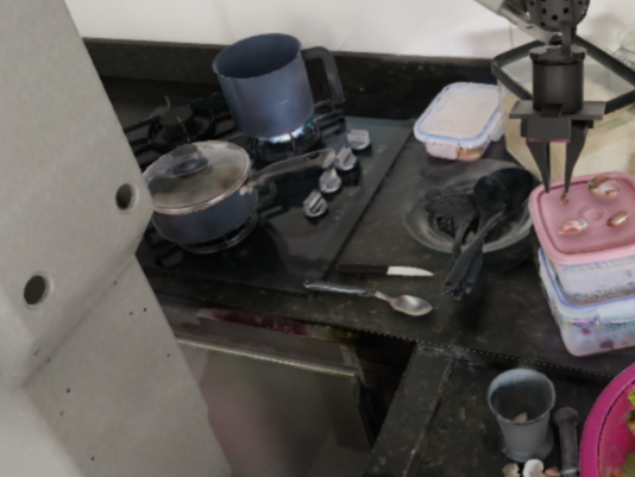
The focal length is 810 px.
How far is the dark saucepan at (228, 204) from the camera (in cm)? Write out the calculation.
Physical size: about 28.1 cm
Opposite edges: (162, 235), (335, 154)
Size in the image = sqrt((335 - 162)^2 + (235 - 154)^2) = 191 px
Distance from the camera = focal length * physical size / size in the image = 810 * 28.1 / 191 = 119.2 cm
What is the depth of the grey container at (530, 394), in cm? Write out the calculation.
Physical size: about 10.9 cm
Opposite edges: (521, 367), (521, 465)
Size in the image = 465 - 367 = 98 px
Distance from the camera = focal length * physical size / size in the image = 810 * 10.9 / 98 = 90.1 cm
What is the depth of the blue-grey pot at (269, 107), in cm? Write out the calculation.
Physical size: about 19.2 cm
Opposite edges: (227, 101), (334, 58)
Size in the image = sqrt((334 - 227)^2 + (101 - 58)^2) = 115 px
Distance from the camera = focal length * physical size / size in the image = 810 * 19.2 / 115 = 135.2 cm
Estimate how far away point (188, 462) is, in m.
0.977
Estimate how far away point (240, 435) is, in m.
1.396
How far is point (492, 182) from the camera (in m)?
1.240
